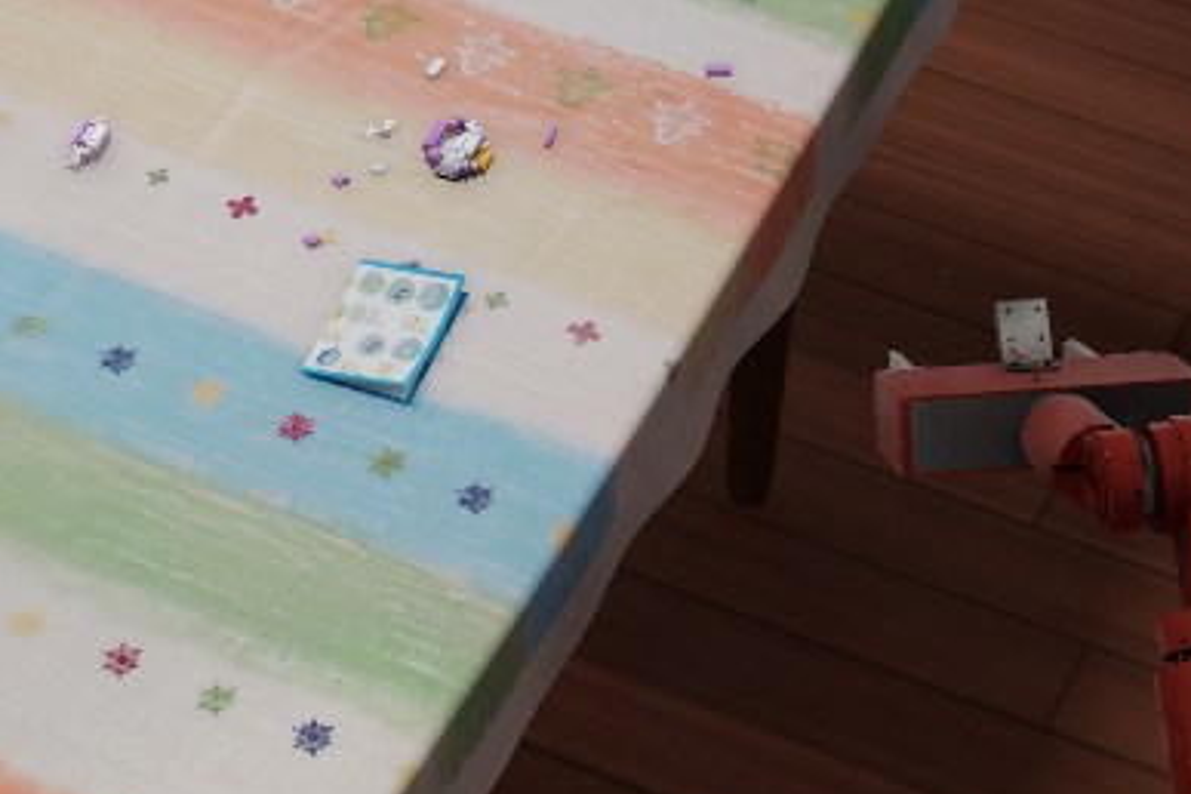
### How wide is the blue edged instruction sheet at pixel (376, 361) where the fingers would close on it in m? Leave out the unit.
0.07

